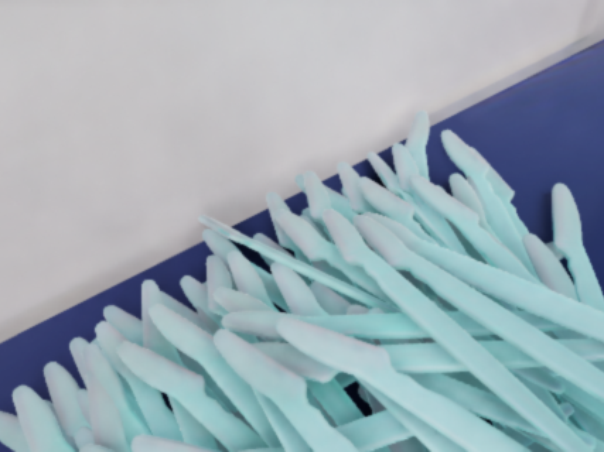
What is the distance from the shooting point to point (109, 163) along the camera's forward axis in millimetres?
228

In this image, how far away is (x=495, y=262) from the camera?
7.46 inches

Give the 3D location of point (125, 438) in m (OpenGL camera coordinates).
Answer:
(-0.071, -0.085, -0.174)

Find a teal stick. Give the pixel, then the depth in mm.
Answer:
(412, 360), 152 mm

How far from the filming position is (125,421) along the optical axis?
17.8 centimetres

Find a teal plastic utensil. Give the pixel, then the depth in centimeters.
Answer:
(201, 407), 17.1 centimeters

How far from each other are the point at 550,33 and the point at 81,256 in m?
0.36

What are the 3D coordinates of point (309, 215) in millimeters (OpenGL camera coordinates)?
(4, 6, -243)

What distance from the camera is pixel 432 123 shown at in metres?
0.33

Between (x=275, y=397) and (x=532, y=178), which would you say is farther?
(x=532, y=178)

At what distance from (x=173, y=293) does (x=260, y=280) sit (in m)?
0.05

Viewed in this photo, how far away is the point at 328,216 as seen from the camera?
21.8 cm

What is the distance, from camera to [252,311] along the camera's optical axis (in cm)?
18.3

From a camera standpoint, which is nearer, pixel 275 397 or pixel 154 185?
pixel 275 397

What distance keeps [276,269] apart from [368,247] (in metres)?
0.04

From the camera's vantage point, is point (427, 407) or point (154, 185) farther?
point (154, 185)

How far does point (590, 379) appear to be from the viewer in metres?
0.13

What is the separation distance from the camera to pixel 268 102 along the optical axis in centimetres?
25.0

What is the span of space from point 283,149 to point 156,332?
136 millimetres
